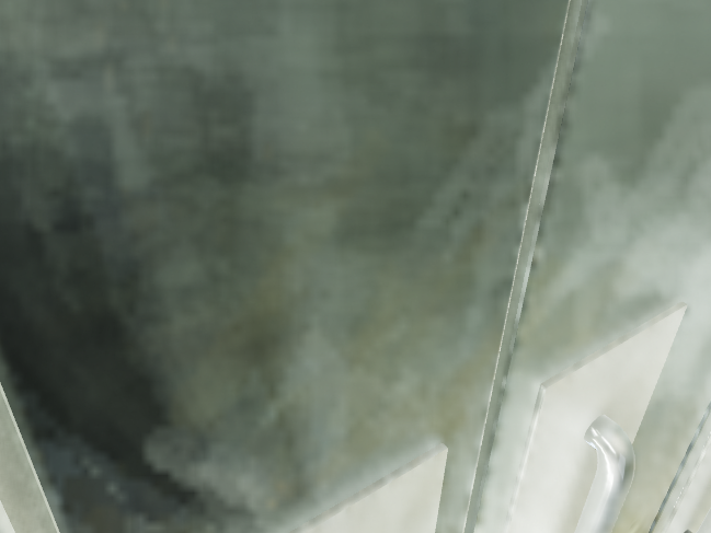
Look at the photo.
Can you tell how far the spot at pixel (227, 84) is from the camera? 6.2 cm
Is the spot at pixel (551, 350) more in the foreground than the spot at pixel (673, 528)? yes
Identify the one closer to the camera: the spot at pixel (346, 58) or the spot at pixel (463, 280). the spot at pixel (346, 58)
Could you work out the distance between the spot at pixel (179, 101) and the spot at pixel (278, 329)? 3.4 cm
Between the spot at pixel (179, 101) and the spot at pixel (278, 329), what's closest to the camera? the spot at pixel (179, 101)
